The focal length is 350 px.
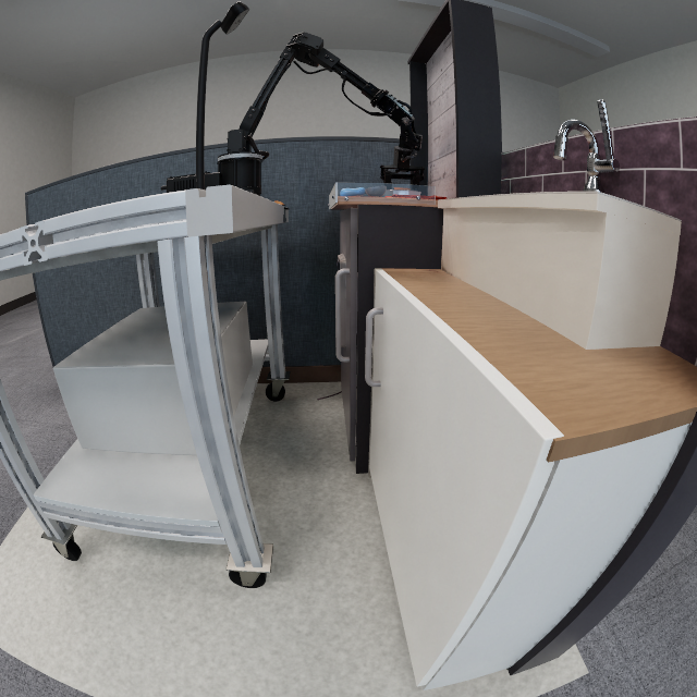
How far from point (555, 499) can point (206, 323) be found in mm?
287

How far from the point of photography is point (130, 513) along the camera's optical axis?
36.1 cm

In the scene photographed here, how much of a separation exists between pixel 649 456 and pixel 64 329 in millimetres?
1533

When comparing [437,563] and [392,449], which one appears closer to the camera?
[437,563]

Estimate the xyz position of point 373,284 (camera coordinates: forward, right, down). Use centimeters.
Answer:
(58.4, 4.2, -10.8)

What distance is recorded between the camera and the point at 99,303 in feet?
3.26

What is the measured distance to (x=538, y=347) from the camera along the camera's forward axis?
0.23 m

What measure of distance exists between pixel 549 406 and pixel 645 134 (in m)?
0.31

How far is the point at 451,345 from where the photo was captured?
0.799 feet

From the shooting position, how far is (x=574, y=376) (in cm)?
18.7

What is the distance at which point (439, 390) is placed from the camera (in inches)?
10.71

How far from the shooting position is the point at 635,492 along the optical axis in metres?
0.16

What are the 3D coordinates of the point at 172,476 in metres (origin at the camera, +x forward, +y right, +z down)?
(0.440, -0.257, 0.187)

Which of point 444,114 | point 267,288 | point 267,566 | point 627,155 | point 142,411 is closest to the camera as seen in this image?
point 627,155

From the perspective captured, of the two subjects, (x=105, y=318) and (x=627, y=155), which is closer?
(x=627, y=155)

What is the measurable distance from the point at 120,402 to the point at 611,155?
70.6 cm

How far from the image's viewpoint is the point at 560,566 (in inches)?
7.08
